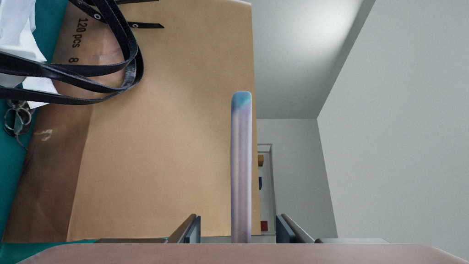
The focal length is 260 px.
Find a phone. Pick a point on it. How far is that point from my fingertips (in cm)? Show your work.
Where the fingertips would meet: pixel (238, 232), depth ≈ 16.9 cm
Phone: pixel (241, 216), depth ≈ 14.8 cm
Forward = object depth - fingertip depth = 14.8 - 16.9 = -2.1 cm
Right of the fingertips ≈ 0.1 cm
Down from the fingertips ≈ -1.6 cm
Distance = √(forward² + right² + down²) = √((-2.1)² + 0.1² + (-1.6)²) = 2.6 cm
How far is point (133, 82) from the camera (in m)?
0.453
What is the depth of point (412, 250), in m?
0.075
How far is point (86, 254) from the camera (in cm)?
7.3
